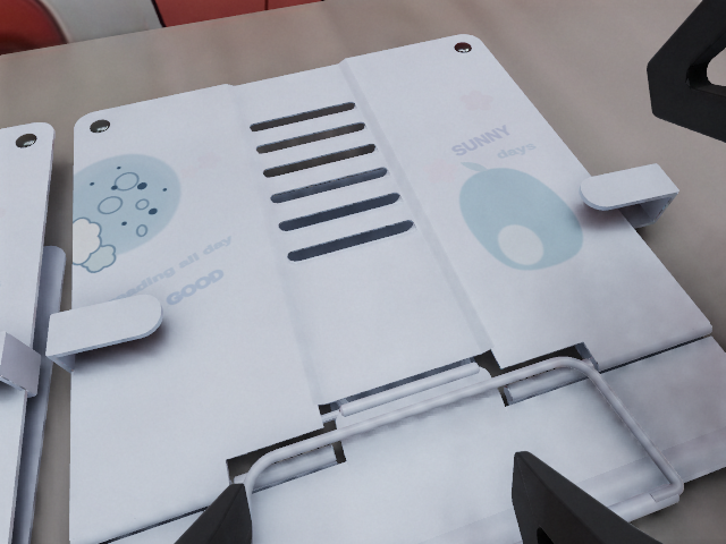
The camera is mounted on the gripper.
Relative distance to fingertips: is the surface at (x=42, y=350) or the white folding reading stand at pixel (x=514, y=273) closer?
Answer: The white folding reading stand at pixel (x=514, y=273)
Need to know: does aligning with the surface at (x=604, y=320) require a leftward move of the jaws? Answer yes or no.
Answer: No
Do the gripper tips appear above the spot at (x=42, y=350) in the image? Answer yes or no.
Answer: No
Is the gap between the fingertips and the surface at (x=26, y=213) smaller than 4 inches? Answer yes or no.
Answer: No
